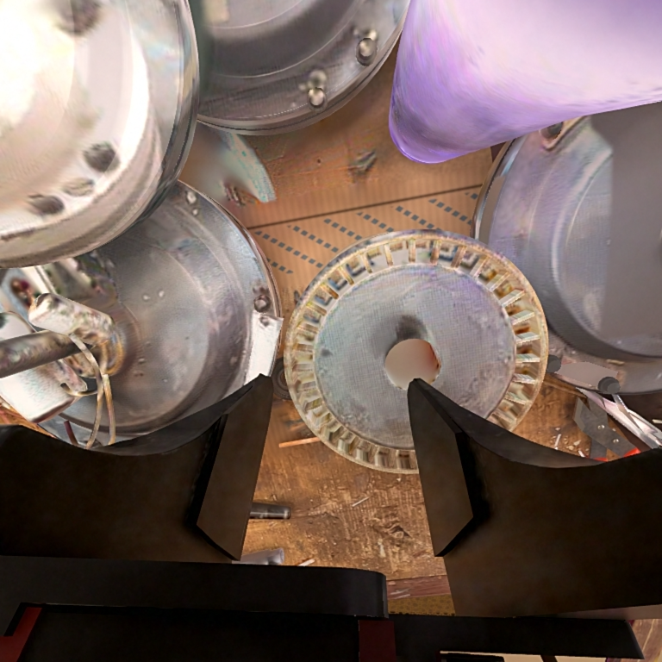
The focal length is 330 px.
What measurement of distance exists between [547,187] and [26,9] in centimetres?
21.0

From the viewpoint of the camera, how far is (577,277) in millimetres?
163

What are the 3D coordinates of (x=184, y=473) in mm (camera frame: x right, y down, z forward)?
(-33, 32, 76)

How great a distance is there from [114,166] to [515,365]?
193mm

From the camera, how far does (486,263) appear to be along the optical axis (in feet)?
0.484

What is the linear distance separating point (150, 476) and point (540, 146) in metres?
0.202

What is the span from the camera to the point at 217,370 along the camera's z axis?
0.628ft

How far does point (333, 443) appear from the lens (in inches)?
6.99

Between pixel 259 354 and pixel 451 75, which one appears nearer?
pixel 451 75

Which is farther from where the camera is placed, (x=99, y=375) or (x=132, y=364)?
(x=132, y=364)

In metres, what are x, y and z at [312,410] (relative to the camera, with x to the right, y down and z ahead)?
(-0.010, 0.043, 0.179)

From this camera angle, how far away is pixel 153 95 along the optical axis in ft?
0.405

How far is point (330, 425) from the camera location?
0.595 ft

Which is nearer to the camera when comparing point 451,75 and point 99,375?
point 451,75

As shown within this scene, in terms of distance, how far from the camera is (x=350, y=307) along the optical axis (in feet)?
0.512

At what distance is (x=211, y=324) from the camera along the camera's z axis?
182 millimetres

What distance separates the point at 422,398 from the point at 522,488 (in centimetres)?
6.0
